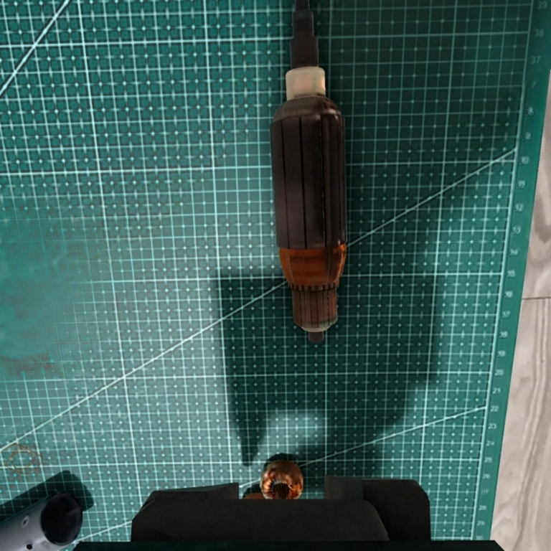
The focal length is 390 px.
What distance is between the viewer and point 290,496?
7.78 inches

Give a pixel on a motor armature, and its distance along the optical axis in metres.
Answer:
[300, 232], 0.149 metres

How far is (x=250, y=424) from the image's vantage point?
0.200m

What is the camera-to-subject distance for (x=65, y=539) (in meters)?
0.199

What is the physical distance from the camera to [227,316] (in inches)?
7.35

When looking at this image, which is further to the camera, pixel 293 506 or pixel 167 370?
pixel 167 370

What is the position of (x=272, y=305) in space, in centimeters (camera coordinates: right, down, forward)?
(-0.1, 1.4, 18.6)

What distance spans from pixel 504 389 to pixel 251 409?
127 millimetres

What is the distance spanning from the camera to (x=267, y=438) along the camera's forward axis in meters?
0.202

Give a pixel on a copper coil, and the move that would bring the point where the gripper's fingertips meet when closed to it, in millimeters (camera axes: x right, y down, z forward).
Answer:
[293,473], offset (6, -5, 8)

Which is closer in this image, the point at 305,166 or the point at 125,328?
the point at 305,166

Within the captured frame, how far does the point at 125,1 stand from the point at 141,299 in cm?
12.4

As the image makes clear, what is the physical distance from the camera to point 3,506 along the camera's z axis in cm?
21.1

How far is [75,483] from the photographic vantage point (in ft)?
0.684

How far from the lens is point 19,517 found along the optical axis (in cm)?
19.3

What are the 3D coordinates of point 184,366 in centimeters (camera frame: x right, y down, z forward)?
(-4.5, 4.5, 19.3)

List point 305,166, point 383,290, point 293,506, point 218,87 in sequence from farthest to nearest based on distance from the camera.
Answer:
point 383,290 → point 218,87 → point 305,166 → point 293,506

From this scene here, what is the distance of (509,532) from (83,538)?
572mm
